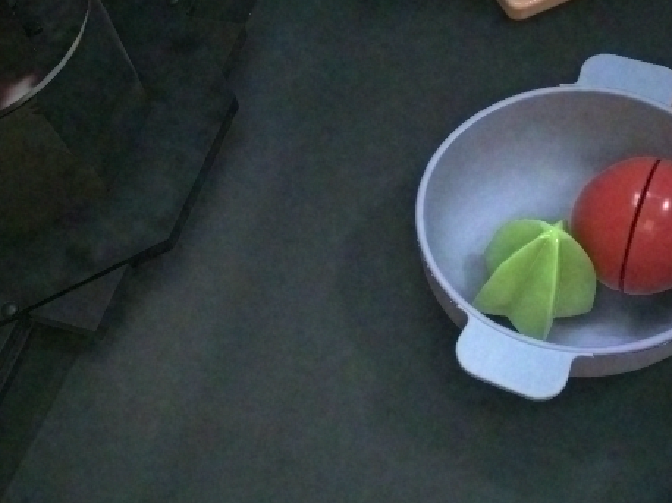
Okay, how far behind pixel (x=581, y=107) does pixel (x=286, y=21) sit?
104 mm
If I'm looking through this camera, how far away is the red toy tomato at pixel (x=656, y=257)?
332 mm
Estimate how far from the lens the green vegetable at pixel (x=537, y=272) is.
343 mm
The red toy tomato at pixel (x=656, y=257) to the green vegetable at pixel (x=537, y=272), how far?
42 mm
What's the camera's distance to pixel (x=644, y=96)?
363 mm
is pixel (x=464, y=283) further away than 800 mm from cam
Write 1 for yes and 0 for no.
0
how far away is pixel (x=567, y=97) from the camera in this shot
373 mm
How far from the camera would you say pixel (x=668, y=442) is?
346 mm
